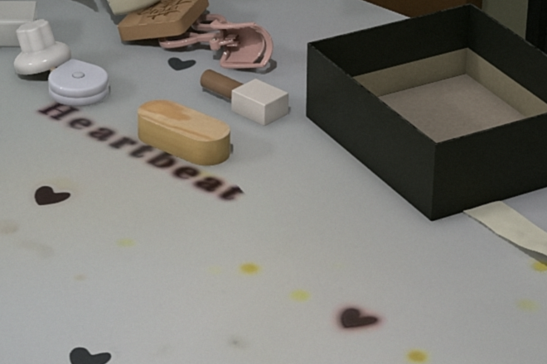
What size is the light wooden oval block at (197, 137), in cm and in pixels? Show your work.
Real size ≈ 8.3 cm
Edges: (137, 114), (230, 151)
Size in pixels = √((230 - 137)² + (151 - 114)²) = 100 px
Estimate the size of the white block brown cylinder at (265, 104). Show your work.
Real size ≈ 5.0 cm
Edges: (232, 90), (287, 114)
Size in pixels = √((287 - 232)² + (114 - 90)²) = 60 px
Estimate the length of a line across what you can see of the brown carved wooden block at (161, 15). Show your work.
Real size ≈ 7.5 cm
Edges: (121, 20), (204, 10)
Size in pixels = √((204 - 121)² + (20 - 10)²) = 84 px
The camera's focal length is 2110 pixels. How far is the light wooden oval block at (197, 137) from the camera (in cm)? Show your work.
Distance from the camera = focal length × real size / size in pixels = 2110 × 8.3 / 100 = 175.1 cm
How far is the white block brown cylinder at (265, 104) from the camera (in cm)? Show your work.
Distance from the camera = focal length × real size / size in pixels = 2110 × 5.0 / 60 = 175.8 cm
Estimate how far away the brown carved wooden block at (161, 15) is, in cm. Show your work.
Distance from the camera = focal length × real size / size in pixels = 2110 × 7.5 / 84 = 188.4 cm
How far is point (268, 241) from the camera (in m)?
1.591
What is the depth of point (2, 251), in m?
1.570
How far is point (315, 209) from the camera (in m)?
1.634
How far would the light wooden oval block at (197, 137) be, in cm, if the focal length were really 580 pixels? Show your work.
Distance from the camera = focal length × real size / size in pixels = 580 × 8.3 / 100 = 48.1 cm
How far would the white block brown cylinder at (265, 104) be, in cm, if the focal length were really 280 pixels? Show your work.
Distance from the camera = focal length × real size / size in pixels = 280 × 5.0 / 60 = 23.3 cm
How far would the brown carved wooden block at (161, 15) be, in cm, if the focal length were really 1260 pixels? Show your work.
Distance from the camera = focal length × real size / size in pixels = 1260 × 7.5 / 84 = 112.5 cm
